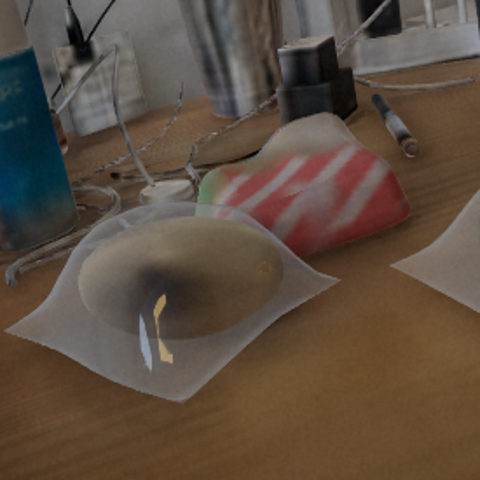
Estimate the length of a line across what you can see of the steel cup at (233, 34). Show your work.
Physical span ≈ 6.9 cm
Edge pixels: (188, 45), (284, 24)
Apparent span = √((284 − 188)² + (45 − 24)²) = 98 px
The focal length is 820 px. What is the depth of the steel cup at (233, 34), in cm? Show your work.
Distance = focal length × physical span ÷ apparent span = 820 × 6.9 ÷ 98 = 57.7 cm
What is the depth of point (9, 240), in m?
0.41
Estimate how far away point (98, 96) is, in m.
0.64
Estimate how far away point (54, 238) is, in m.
0.42
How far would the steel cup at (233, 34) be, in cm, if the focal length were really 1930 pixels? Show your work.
Distance = focal length × physical span ÷ apparent span = 1930 × 6.9 ÷ 98 = 135.9 cm
